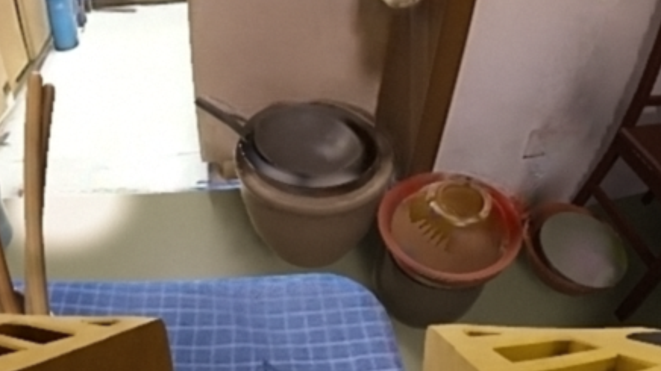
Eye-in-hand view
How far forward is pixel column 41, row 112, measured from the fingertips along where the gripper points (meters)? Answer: roughly 0.053 m
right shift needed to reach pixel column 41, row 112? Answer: no
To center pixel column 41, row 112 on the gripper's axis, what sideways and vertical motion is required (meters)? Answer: left by 0.081 m, up by 0.034 m
